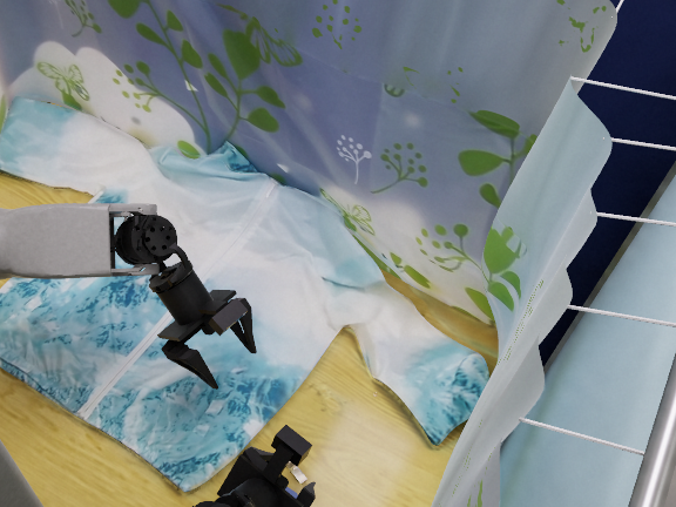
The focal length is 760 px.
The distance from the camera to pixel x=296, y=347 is 1222 millimetres.
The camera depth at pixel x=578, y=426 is 769 millimetres.
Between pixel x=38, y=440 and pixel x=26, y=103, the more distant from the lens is pixel x=26, y=103.
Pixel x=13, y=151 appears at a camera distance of 1402 millimetres.
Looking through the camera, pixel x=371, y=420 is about 1163 millimetres away.
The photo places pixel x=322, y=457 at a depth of 1121 millimetres.
